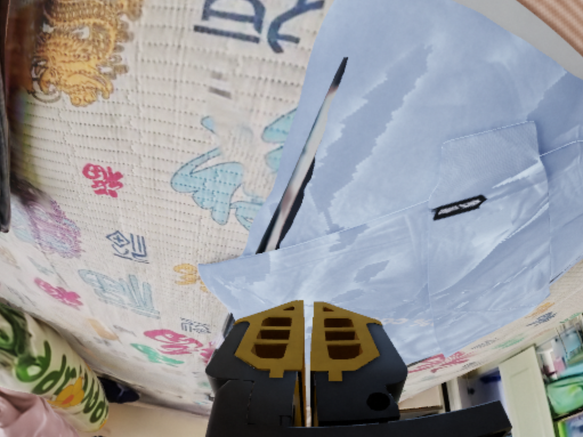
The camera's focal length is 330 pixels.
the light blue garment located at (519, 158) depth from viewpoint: 0.202 meters
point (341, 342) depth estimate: 0.099 meters
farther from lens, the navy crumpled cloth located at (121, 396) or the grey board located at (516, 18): the navy crumpled cloth
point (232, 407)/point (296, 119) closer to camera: point (232, 407)
